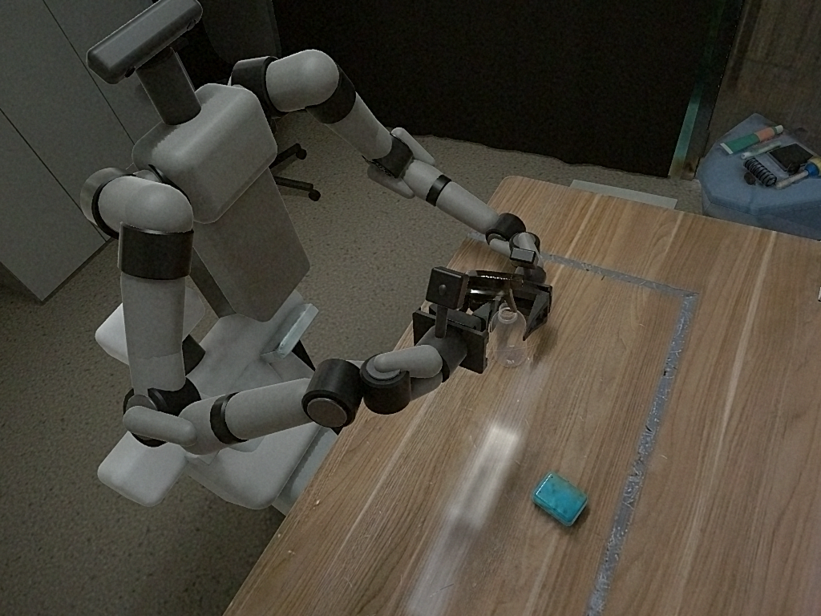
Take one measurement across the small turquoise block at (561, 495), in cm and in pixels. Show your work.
Physical span ≈ 5.4 cm
Opposite edges: (549, 513), (570, 484)
Span in pixels = √((570 - 549)² + (513 - 484)²) = 36 px
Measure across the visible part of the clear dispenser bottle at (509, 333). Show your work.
Physical span ≈ 5.5 cm
Opposite edges: (491, 335), (524, 333)
Span in pixels = √((524 - 491)² + (335 - 333)²) = 33 px
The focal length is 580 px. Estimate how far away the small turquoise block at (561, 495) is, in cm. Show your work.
Depth = focal length · physical span / span in pixels = 580 · 5.4 / 36 = 87.0 cm
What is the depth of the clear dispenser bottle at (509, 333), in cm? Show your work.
Depth = focal length · physical span / span in pixels = 580 · 5.5 / 33 = 96.7 cm
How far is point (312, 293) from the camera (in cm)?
242.4
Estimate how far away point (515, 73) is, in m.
2.458
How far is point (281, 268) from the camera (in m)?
1.095
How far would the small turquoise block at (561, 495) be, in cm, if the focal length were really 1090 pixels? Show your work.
Depth = focal length · physical span / span in pixels = 1090 · 5.4 / 36 = 163.5 cm
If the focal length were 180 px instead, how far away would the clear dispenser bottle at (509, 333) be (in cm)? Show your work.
Depth = focal length · physical span / span in pixels = 180 · 5.5 / 33 = 30.0 cm
